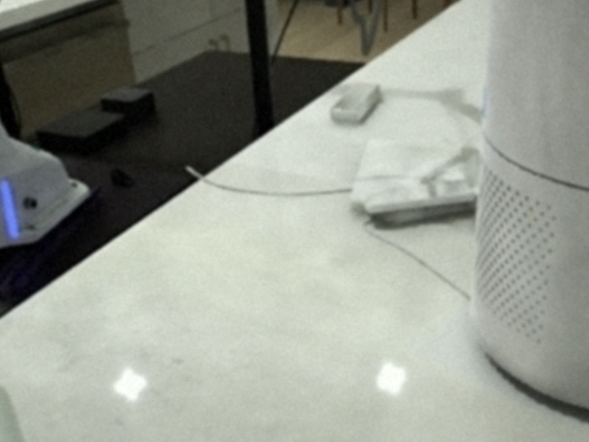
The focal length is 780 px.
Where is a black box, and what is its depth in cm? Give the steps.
Pixel: (84, 140)
Opposite edges: (40, 127), (122, 136)
Size in the image = √((122 − 40)² + (136 − 127)²) = 82 px
Physical size ≈ 14.4 cm
Depth = focal length × physical size ÷ size in the image = 780 × 14.4 ÷ 82 = 137.0 cm
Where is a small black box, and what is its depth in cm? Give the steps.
Pixel: (141, 112)
Opposite edges: (100, 107), (155, 107)
Size in the image = 155 − 100 = 55 px
Physical size ≈ 10.3 cm
Depth = focal length × physical size ÷ size in the image = 780 × 10.3 ÷ 55 = 146.1 cm
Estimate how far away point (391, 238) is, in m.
0.783
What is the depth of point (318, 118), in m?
1.078
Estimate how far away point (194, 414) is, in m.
0.569
